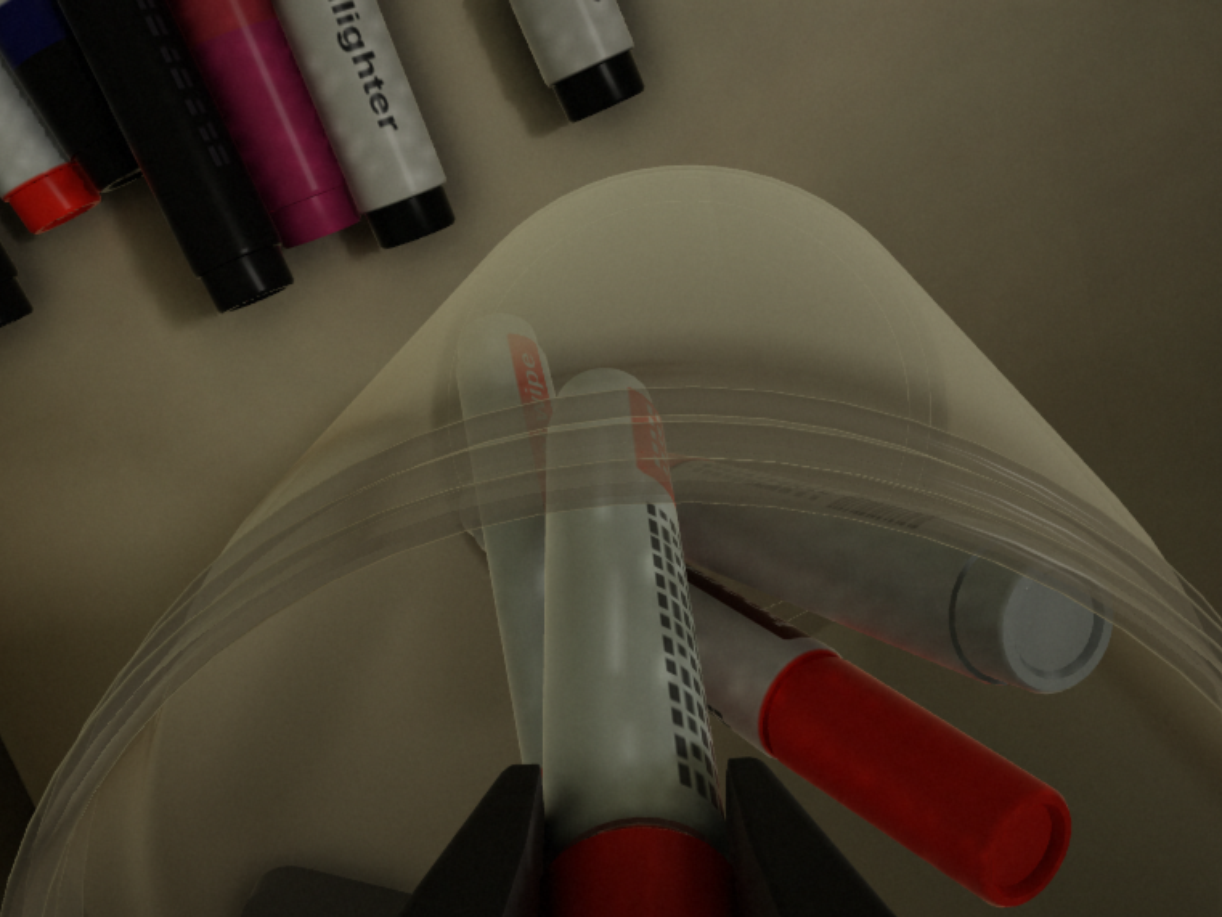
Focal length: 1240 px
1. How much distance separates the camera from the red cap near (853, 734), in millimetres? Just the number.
157
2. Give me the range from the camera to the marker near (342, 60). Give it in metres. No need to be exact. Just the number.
0.21
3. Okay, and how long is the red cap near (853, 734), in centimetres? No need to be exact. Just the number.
4
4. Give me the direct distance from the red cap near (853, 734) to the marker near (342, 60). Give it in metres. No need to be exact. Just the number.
0.14
